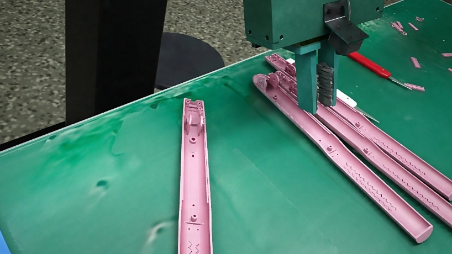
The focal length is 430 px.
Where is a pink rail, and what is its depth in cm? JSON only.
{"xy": [319, 135], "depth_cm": 51.3}
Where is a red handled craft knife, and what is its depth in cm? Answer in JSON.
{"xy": [359, 60], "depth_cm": 67.8}
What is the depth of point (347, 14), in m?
0.43
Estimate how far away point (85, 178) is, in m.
0.40
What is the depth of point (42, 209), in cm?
36.6
